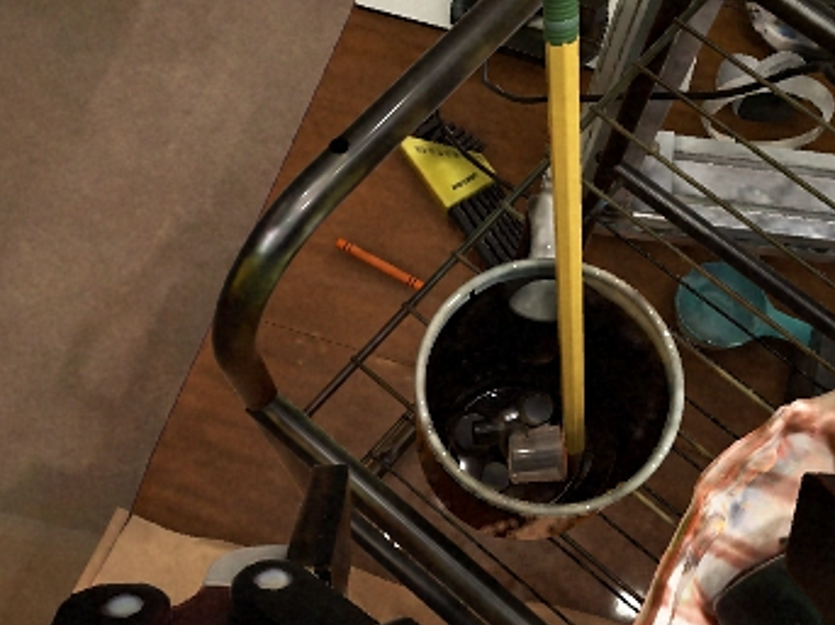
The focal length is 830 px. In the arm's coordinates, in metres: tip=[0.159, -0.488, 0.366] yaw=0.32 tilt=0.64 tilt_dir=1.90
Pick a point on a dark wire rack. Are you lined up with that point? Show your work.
Dark wire rack: at (402, 103)
Where the gripper would land if it went straight down: (451, 603)
Gap right in the picture ≈ -0.036 m
Gap up in the picture ≈ 0.120 m
Picture right, in the arm's axes = (cos(yaw), sin(yaw)) = (cos(0.32), sin(0.32)) = (0.949, 0.315)
Picture up, in the arm's axes = (-sin(yaw), cos(yaw)) = (-0.315, 0.949)
Move = gap right × picture right + gap up × picture up = -0.036 × (0.949, 0.315) + 0.120 × (-0.315, 0.949) = (-0.072, 0.103) m
Target = tip + move = (0.159, -0.488) + (-0.072, 0.103) = (0.087, -0.385) m
Distance to move = √((-0.072)² + 0.103²) = 0.126 m
Lined up (within 0.02 m)? 0.126 ≥ 0.02, so no
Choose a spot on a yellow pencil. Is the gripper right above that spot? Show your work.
Yellow pencil: at (561, 156)
Where the gripper would land if it went straight down: (451, 603)
Gap right in the picture ≈ 0.003 m
Gap up in the picture ≈ 0.083 m
Picture right, in the arm's axes = (cos(yaw), sin(yaw)) = (cos(0.32), sin(0.32)) = (0.949, 0.315)
Picture up, in the arm's axes = (-sin(yaw), cos(yaw)) = (-0.315, 0.949)
Move = gap right × picture right + gap up × picture up = 0.003 × (0.949, 0.315) + 0.083 × (-0.315, 0.949) = (-0.023, 0.080) m
Target = tip + move = (0.159, -0.488) + (-0.023, 0.080) = (0.136, -0.408) m
Distance to move = √((-0.023)² + 0.080²) = 0.083 m
Lined up (within 0.02 m)? 0.083 ≥ 0.02, so no
